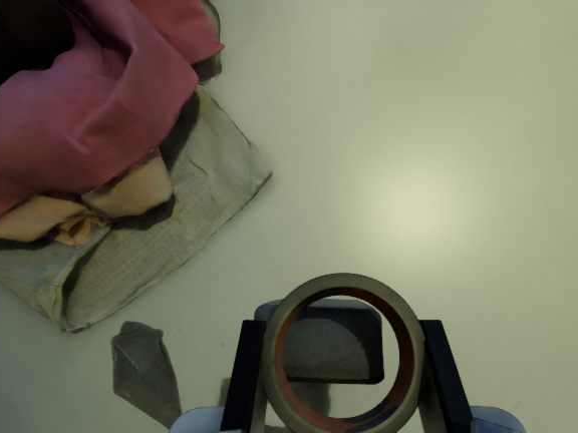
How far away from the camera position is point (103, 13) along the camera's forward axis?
25.3 centimetres

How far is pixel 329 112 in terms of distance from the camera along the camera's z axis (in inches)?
12.26

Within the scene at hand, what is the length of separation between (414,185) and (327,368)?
0.563 feet

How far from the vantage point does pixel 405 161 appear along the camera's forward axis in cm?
30.0

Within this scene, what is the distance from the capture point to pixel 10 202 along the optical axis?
0.277m

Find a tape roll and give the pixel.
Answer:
(413, 368)

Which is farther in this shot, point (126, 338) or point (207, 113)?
point (207, 113)

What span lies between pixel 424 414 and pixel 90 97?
0.727ft

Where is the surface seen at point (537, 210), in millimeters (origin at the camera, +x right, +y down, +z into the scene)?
(164, -4, 286)

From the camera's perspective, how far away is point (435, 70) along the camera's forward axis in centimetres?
31.0

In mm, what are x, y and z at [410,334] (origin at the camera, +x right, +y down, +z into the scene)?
(34, 32, 121)

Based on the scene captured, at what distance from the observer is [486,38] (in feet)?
1.018

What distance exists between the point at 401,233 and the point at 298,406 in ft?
0.599

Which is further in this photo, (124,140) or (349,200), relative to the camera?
(349,200)

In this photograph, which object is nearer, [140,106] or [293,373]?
[293,373]

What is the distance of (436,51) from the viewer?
0.312m

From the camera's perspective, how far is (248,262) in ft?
0.979

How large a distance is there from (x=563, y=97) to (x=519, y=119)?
0.116 ft
